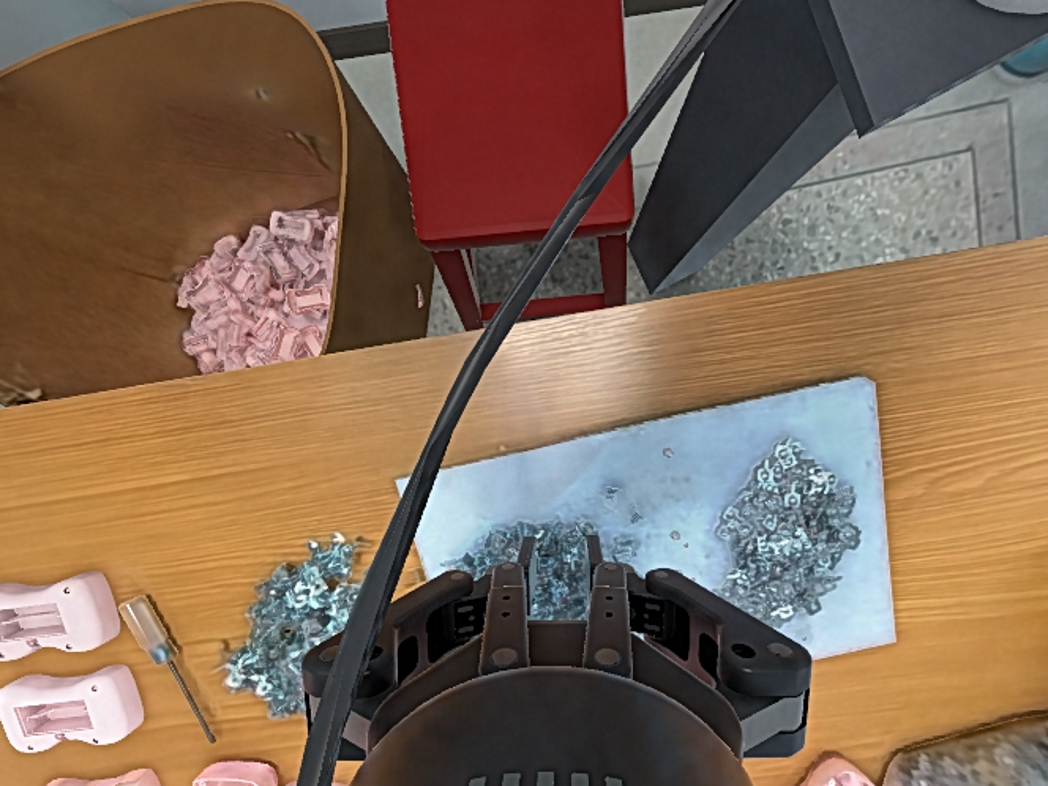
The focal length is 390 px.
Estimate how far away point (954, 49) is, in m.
0.218
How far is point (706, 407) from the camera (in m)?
0.255
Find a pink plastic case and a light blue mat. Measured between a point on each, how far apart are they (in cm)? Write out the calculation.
Pink plastic case: at (57, 699), depth ≈ 27.1 cm
Light blue mat: at (834, 439), depth ≈ 24.9 cm
Difference in the image plane ≈ 55.5 cm
Depth difference = 27.1 − 24.9 = 2.2 cm
Straight-line distance = √(difference in the image plane² + depth difference²) = √(55.5² + 2.2²) = 55.5 cm
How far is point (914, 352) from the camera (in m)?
0.249
